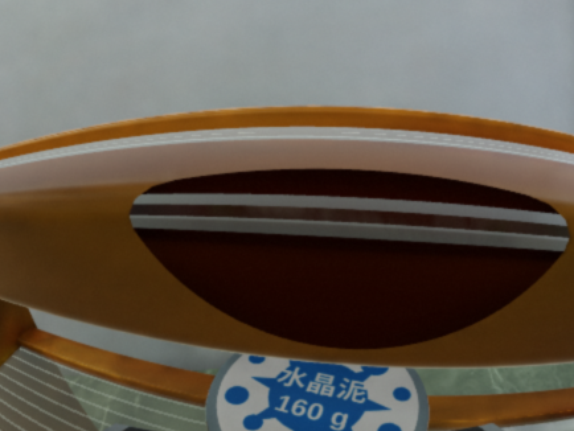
**Question:** Depth reading at point (483, 64)? [centimeters] Just the number.
**Answer:** 29.8

**Question:** Let me know the depth of point (285, 78). [centimeters] Just the number.
**Answer:** 27.7

**Question:** Depth reading at point (373, 36)? [centimeters] Just the number.
**Answer:** 27.4

**Question:** For this image, is point (315, 385) less than 10 cm away from the camera?
**Answer:** yes

**Question:** Estimate depth: point (377, 29). [centimeters] Just the number.
**Answer:** 27.3

**Question:** Tell me the distance from the viewpoint to point (331, 11). [centimeters] Just the number.
**Answer:** 26.1

